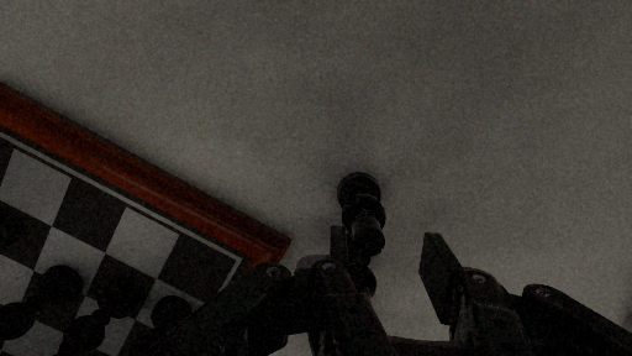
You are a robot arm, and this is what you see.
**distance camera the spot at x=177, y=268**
Approximately 0.25 metres.

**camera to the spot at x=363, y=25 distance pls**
Approximately 0.22 metres.

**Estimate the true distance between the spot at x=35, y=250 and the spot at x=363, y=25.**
Approximately 0.27 metres.

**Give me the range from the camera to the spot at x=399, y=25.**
Approximately 0.22 metres.

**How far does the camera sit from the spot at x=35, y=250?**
Approximately 0.25 metres.

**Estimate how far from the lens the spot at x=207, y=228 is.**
Approximately 0.24 metres.

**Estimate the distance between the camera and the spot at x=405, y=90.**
Approximately 0.23 metres.

